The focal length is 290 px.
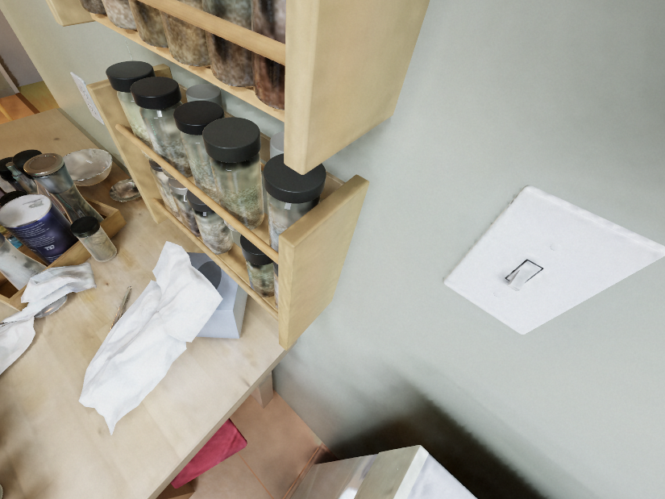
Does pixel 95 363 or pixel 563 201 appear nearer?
pixel 563 201

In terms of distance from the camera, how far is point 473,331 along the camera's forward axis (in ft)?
0.94

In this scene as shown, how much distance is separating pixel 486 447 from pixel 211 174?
1.533 feet

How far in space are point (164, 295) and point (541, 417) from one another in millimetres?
509

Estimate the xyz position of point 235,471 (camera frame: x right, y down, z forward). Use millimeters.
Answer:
(-394, 864, 1162)

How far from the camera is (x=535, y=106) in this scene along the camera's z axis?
154mm

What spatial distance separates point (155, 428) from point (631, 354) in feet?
1.91

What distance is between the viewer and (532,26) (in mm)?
136

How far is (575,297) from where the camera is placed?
201 mm

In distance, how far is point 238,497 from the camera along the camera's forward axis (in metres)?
1.12

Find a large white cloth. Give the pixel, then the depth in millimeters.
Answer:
[141, 346], 415 millimeters

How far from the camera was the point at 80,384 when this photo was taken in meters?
0.47

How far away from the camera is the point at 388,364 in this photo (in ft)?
1.45

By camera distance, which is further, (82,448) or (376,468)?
(82,448)

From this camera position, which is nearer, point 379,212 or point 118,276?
point 379,212

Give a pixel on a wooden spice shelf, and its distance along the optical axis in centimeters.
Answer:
(328, 237), 24.3 centimeters

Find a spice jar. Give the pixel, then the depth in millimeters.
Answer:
(236,138), 223 millimeters

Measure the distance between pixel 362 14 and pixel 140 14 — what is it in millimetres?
177

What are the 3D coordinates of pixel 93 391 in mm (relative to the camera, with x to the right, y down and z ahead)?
(-371, 217, 421)

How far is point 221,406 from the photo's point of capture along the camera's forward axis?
495 mm
